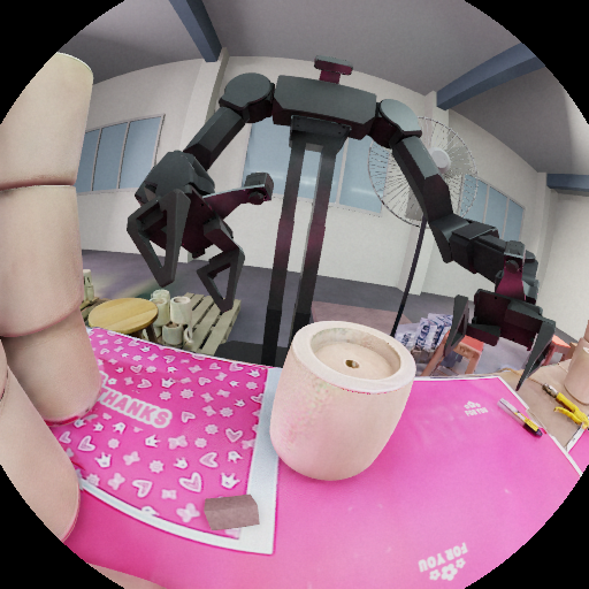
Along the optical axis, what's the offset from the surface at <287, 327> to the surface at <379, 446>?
-177.6 cm

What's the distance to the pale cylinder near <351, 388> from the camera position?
15.6 cm

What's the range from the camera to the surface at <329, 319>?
203.1 cm

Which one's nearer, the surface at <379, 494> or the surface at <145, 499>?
The surface at <145, 499>

